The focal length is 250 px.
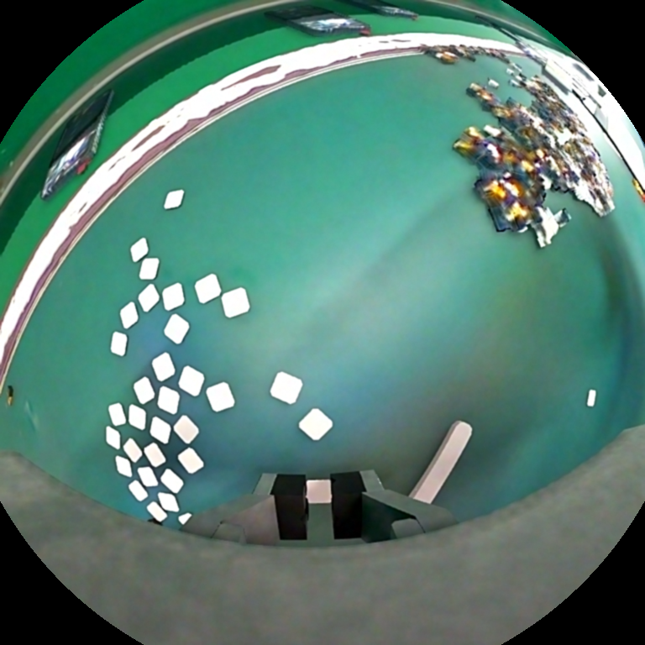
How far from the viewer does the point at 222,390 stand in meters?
0.087

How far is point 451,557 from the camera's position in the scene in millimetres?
21

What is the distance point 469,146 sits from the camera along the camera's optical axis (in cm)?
10.3

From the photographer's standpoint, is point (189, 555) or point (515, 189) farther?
point (515, 189)

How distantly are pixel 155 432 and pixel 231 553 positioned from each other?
8.3cm

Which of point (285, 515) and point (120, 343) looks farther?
point (120, 343)

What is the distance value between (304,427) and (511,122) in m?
0.240

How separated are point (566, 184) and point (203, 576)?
24.2 cm

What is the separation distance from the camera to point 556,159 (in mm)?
106

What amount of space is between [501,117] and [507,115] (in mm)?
14

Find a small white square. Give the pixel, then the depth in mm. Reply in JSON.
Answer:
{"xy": [193, 385], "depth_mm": 87}

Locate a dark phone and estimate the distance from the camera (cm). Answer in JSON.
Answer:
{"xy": [317, 34], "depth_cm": 15.8}

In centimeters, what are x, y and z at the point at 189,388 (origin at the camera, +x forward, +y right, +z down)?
(8.7, -5.2, 2.6)

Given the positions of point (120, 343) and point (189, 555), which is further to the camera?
point (120, 343)

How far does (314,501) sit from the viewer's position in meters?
0.072

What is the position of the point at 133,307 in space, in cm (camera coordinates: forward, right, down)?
(9.1, -8.3, -0.6)

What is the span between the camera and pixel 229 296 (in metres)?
0.092

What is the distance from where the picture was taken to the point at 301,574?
21 millimetres

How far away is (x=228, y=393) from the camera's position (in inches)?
3.42
